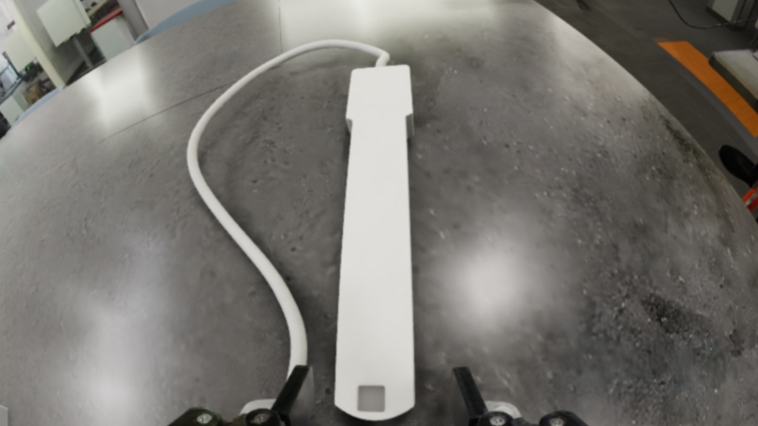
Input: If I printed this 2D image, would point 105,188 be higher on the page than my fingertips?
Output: Yes.
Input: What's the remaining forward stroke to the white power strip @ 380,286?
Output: 3.7 centimeters.
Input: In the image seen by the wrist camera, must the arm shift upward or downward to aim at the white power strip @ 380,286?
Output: Up.
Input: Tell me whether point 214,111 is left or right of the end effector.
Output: Left.
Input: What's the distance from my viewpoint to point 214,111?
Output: 27.6 centimeters.
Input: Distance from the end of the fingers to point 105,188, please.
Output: 35.5 centimeters.
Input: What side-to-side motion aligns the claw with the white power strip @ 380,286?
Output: Left: 0.1 centimeters.
